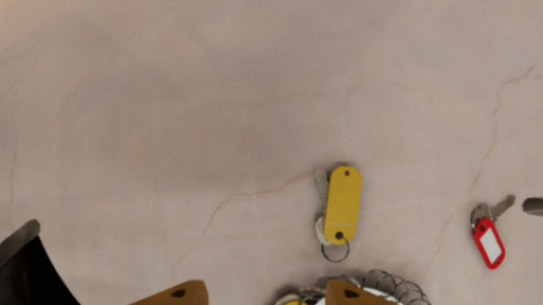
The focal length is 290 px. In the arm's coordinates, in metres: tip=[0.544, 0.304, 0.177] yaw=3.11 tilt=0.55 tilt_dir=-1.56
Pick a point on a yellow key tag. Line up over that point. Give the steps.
Yellow key tag: pixel (336, 199)
Where the gripper would land: (272, 240)
Error right in the picture ≈ 0.041 m
Error up in the picture ≈ 0.028 m
Picture right, in the arm's axes = (cos(yaw), sin(yaw)) = (cos(3.11), sin(3.11)) = (-1.000, 0.032)
Picture up, in the arm's axes = (-sin(yaw), cos(yaw)) = (-0.032, -1.000)
Move = error right × picture right + error up × picture up = 0.041 × (-1.000, 0.032) + 0.028 × (-0.032, -1.000) = (-0.042, -0.027) m
Goal = tip + move = (0.544, 0.304) + (-0.042, -0.027) = (0.502, 0.277) m
Distance to move = √((-0.042)² + (-0.027)²) = 0.050 m
Already lined up (within 0.02 m)? 0.050 ≥ 0.02, so no
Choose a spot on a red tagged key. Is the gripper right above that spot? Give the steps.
Red tagged key: pixel (483, 241)
Where the gripper would land: (272, 240)
Error right in the picture ≈ 0.163 m
Error up in the picture ≈ -0.007 m
Picture right, in the arm's axes = (cos(yaw), sin(yaw)) = (cos(3.11), sin(3.11)) = (-1.000, 0.032)
Picture up, in the arm's axes = (-sin(yaw), cos(yaw)) = (-0.032, -1.000)
Move = error right × picture right + error up × picture up = 0.163 × (-1.000, 0.032) + (-0.007) × (-0.032, -1.000) = (-0.163, 0.012) m
Goal = tip + move = (0.544, 0.304) + (-0.163, 0.012) = (0.381, 0.316) m
Distance to move = √((-0.163)² + 0.012²) = 0.163 m
Lined up (within 0.02 m)? 0.163 ≥ 0.02, so no
